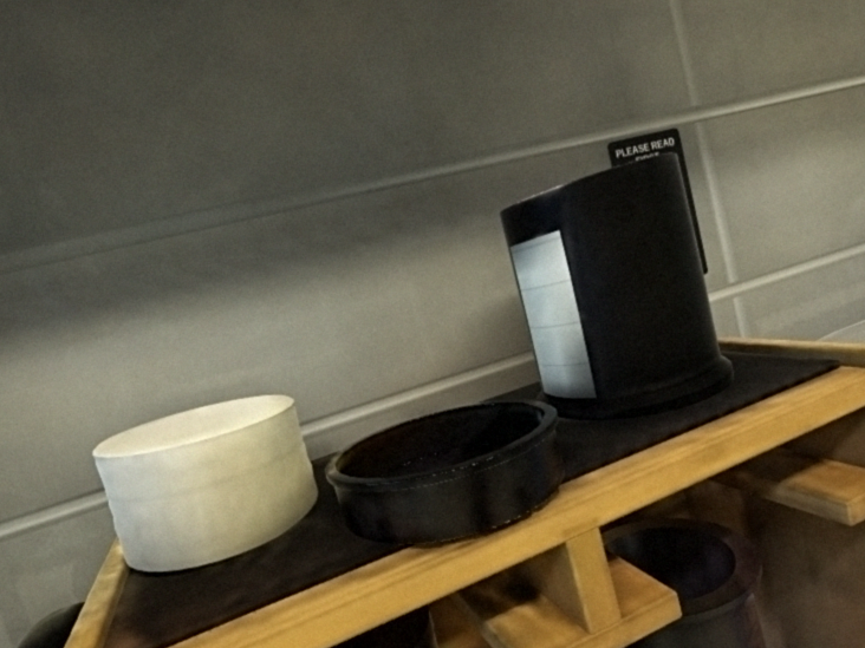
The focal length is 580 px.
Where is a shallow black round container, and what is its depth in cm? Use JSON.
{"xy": [413, 486], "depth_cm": 14.4}
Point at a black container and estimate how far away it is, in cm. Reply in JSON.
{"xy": [585, 257], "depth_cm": 19.8}
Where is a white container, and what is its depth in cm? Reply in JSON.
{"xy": [164, 510], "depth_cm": 16.5}
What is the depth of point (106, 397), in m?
0.246
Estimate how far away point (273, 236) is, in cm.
26.4
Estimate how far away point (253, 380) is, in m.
0.264
